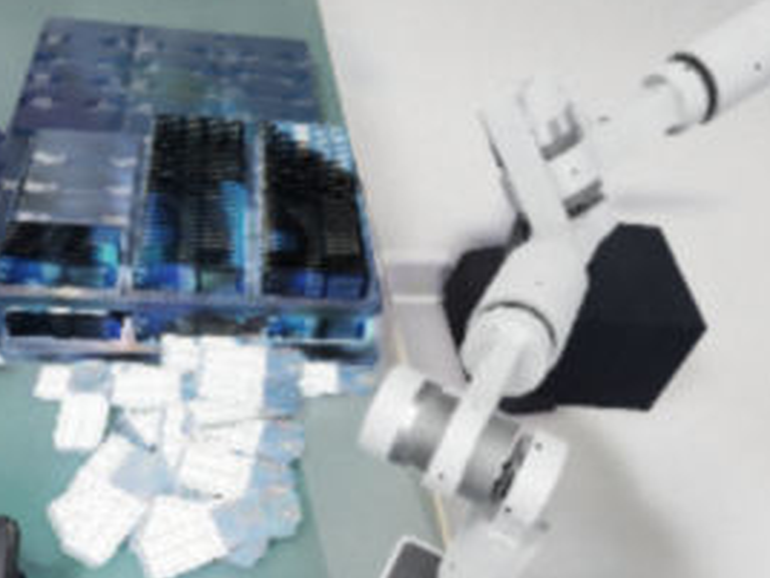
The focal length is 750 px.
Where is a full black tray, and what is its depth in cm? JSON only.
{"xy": [251, 225], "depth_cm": 95.5}
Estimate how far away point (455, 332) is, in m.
2.074
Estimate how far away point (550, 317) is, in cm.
42.9
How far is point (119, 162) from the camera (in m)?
0.997
